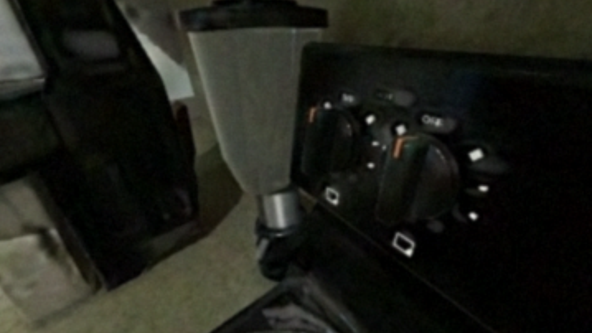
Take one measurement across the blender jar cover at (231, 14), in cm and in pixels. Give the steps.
Actual size: about 13.2 cm
Endpoints: (176, 16), (328, 11)
Apparent size = sqrt((328 - 176)^2 + (16 - 11)^2) = 152 px
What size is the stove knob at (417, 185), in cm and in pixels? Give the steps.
Actual size: about 5.1 cm
Endpoints: (415, 219), (421, 133)
Apparent size = sqrt((421 - 415)^2 + (219 - 133)^2) = 86 px
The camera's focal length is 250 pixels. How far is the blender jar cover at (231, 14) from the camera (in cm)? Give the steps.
Distance = focal length * actual size / apparent size = 250 * 13.2 / 152 = 21.7 cm
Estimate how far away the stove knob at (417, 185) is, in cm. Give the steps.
Distance = focal length * actual size / apparent size = 250 * 5.1 / 86 = 14.8 cm
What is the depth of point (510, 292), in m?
0.133
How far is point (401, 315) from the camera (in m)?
0.243
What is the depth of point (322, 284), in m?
0.301
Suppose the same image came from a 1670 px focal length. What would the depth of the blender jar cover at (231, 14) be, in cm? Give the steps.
Distance = focal length * actual size / apparent size = 1670 * 13.2 / 152 = 145.0 cm
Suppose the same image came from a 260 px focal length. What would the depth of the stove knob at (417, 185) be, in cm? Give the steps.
Distance = focal length * actual size / apparent size = 260 * 5.1 / 86 = 15.4 cm
